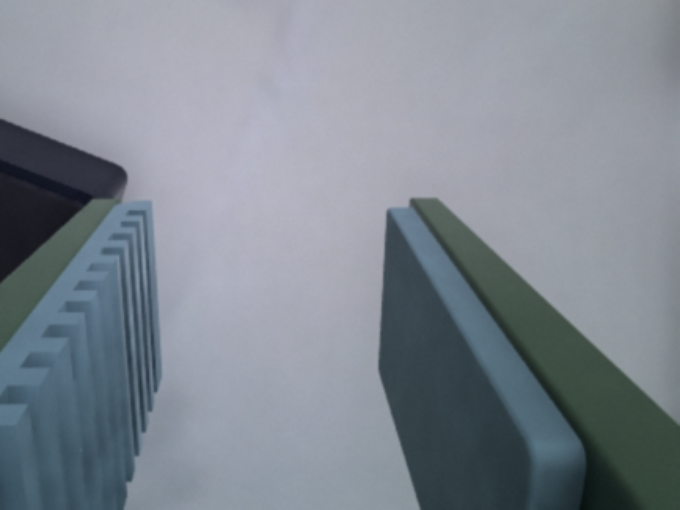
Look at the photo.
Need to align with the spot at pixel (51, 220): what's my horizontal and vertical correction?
left 3.6 cm; up 0.0 cm

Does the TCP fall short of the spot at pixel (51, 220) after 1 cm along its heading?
yes

